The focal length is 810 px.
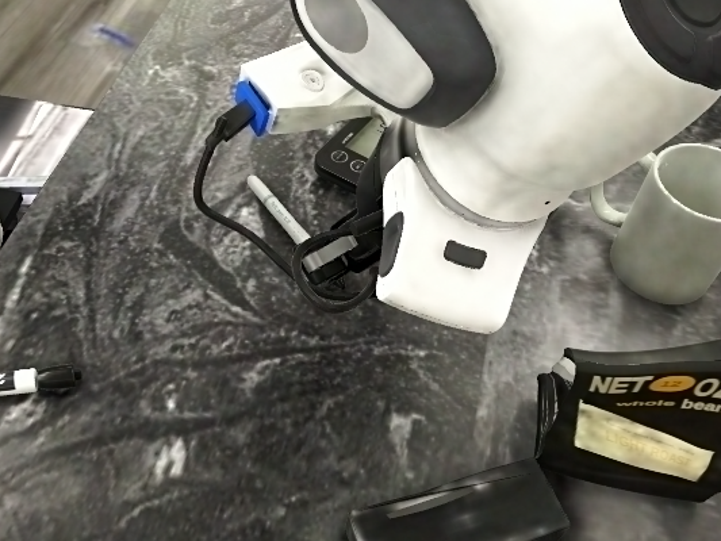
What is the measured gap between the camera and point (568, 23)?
27.7cm

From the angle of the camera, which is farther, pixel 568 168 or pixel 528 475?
pixel 528 475

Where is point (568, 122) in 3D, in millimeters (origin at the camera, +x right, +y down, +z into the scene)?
(77, -55, 301)

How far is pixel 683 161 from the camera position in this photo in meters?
0.621

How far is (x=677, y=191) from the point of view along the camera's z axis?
645mm

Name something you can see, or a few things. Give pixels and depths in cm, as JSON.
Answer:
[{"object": "white mug", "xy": [658, 233], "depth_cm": 59.2}, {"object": "small black bag", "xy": [609, 401], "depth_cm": 45.3}]

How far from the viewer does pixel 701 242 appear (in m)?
0.578

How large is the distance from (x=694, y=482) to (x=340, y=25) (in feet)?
1.157

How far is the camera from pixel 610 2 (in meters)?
0.265

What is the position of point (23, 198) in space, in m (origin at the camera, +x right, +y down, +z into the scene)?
(-0.366, -0.079, 0.873)

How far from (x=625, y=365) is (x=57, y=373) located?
350mm

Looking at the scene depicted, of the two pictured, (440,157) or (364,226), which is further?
(364,226)

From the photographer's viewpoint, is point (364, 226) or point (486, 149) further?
point (364, 226)

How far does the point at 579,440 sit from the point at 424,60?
0.276m

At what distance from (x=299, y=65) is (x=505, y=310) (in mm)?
164

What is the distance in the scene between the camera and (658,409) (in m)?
0.455

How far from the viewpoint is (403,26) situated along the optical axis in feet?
0.974

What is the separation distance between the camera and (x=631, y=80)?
0.277 metres
